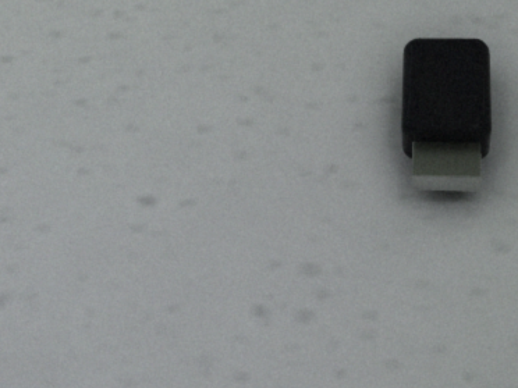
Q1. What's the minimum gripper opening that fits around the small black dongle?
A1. 1.6 cm

